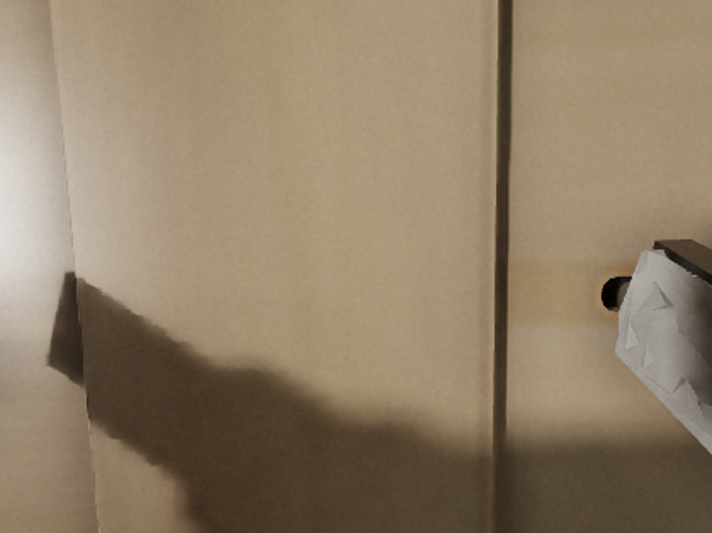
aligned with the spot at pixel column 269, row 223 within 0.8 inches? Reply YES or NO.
YES.
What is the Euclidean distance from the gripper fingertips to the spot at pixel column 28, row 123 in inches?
2.0
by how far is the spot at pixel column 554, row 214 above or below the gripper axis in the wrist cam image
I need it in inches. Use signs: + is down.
-0.3
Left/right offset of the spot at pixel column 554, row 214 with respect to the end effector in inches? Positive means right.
+1.5
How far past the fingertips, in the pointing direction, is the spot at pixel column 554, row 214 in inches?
0.7
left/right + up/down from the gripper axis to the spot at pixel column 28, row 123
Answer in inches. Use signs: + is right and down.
(-1.6, -0.8)
